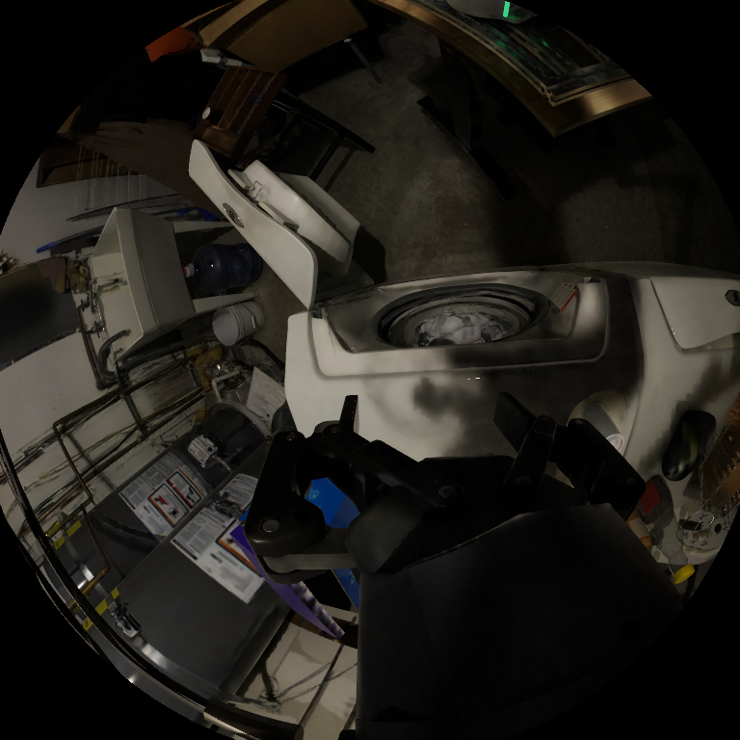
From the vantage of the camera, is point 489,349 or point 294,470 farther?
point 489,349

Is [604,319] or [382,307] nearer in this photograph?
[604,319]

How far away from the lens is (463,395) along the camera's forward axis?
1.332ft

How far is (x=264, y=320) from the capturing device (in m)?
1.635

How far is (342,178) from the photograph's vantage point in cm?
113.2

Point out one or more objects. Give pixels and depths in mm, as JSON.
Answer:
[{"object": "black stool", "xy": [279, 100], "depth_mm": 515}, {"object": "blue water jug", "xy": [224, 270], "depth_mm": 1187}, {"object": "brown wooden tray", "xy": [245, 93], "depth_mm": 463}, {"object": "washing machine door", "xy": [315, 241], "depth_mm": 552}]

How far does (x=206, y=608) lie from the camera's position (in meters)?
0.393

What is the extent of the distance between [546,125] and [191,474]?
1615mm

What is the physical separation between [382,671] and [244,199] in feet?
1.955

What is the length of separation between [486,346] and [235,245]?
4.801 feet

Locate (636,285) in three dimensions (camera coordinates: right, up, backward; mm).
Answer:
(462, 146, -291)

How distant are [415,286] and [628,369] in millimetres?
679

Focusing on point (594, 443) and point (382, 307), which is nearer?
point (594, 443)

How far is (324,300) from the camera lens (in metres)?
0.575

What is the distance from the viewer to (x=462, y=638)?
2.2 cm

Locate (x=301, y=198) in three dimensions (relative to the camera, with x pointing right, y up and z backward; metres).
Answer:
(-0.148, 0.367, -0.490)

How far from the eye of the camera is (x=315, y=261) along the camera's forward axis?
0.428 meters

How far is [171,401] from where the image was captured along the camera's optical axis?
1.327 meters
